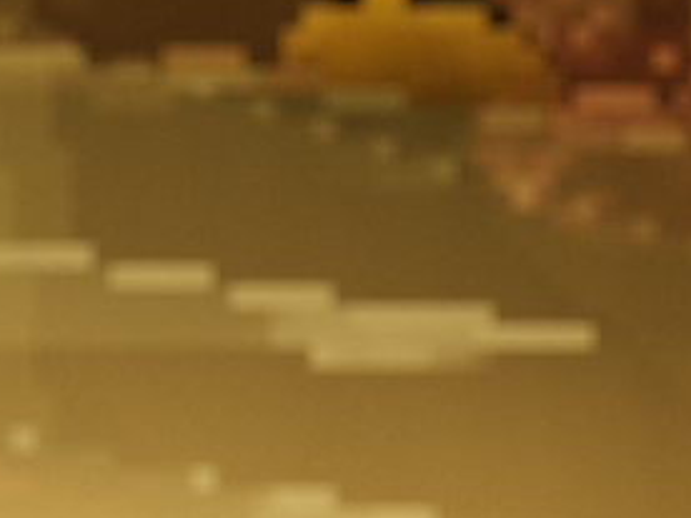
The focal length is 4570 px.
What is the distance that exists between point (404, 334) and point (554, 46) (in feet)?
0.11

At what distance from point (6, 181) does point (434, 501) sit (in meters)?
0.04

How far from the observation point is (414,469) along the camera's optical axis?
38.2cm

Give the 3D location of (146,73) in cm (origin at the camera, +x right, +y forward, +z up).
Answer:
(-1.6, 36.9, 1.5)

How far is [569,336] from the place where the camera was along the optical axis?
36.9 centimetres

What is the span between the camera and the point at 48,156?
376 mm

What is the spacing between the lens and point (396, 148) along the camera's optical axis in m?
0.36

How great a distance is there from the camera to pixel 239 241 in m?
0.38

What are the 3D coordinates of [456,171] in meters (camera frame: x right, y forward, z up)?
(0.009, 0.364, 0.007)

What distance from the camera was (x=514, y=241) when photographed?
0.37 metres

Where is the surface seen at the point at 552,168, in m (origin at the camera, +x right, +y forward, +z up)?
(0.016, 0.361, 0.007)

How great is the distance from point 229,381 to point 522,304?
1.13 inches

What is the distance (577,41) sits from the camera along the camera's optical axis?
354 millimetres

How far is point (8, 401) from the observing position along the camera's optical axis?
0.39 metres

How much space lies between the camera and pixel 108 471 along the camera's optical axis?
15.46 inches
